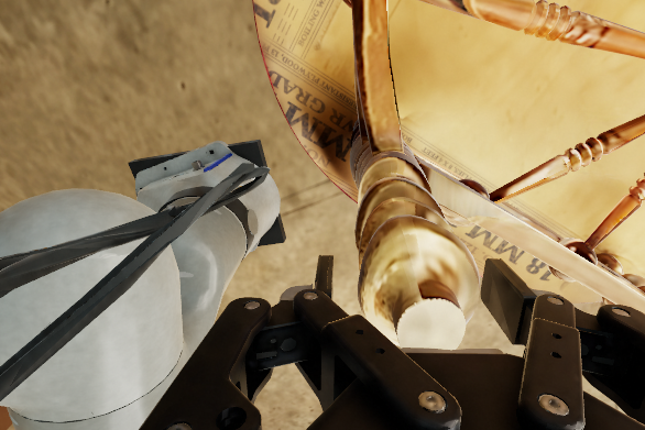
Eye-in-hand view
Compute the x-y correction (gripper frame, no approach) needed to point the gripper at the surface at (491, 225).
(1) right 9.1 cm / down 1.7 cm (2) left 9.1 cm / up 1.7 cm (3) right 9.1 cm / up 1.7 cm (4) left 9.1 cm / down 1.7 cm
(1)
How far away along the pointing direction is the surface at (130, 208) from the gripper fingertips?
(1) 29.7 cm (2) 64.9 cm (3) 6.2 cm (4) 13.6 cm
(3)
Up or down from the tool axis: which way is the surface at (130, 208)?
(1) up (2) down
(1)
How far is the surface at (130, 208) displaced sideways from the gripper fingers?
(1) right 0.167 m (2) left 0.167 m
(2)
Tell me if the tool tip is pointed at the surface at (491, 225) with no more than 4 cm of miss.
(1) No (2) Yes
(1)
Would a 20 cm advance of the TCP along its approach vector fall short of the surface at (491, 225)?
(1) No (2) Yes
(1)
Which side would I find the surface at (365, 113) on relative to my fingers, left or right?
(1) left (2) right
(1)
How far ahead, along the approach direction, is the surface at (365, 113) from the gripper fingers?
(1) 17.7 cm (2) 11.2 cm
(2)
